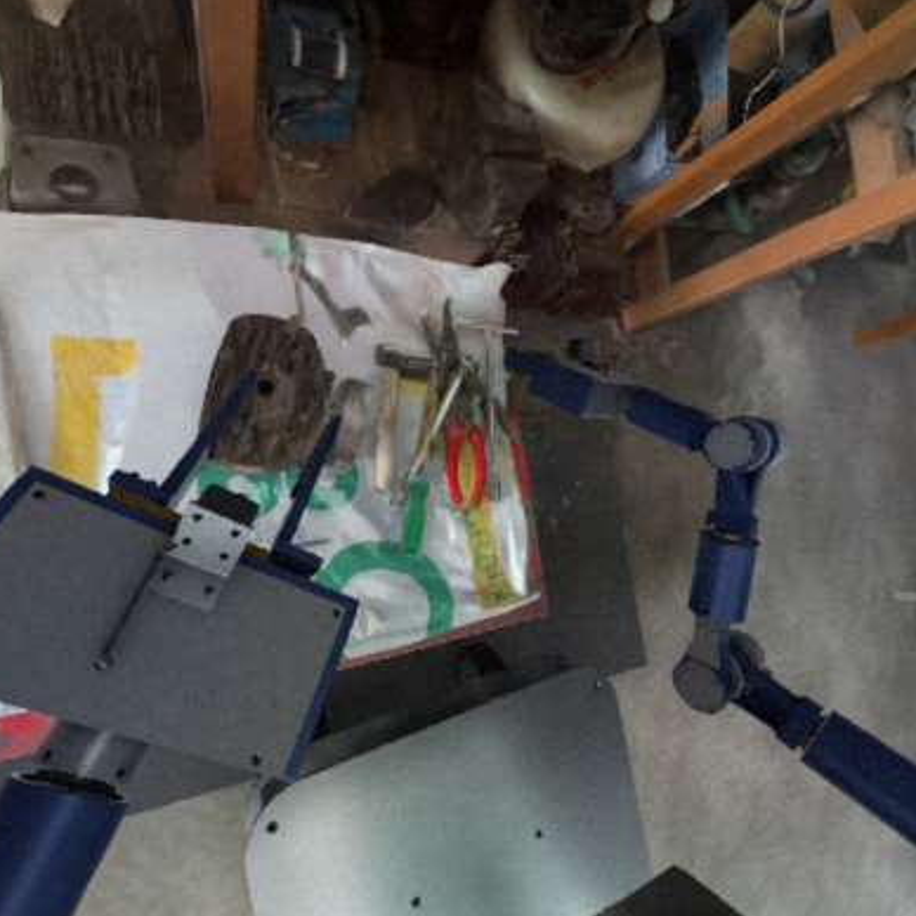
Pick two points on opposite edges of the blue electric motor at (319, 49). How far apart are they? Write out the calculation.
Actual size ≈ 11.9 cm
Edge pixels: (267, 51), (358, 49)
Size in pixels = sqrt((358 - 267)^2 + (51 - 49)^2) = 91 px
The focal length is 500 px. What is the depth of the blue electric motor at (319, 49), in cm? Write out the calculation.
Depth = focal length * actual size / size in pixels = 500 * 11.9 / 91 = 65.4 cm
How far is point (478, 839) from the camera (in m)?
0.635
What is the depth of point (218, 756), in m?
0.202
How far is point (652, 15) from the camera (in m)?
0.670
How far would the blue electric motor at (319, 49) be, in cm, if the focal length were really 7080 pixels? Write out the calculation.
Depth = focal length * actual size / size in pixels = 7080 * 11.9 / 91 = 925.8 cm
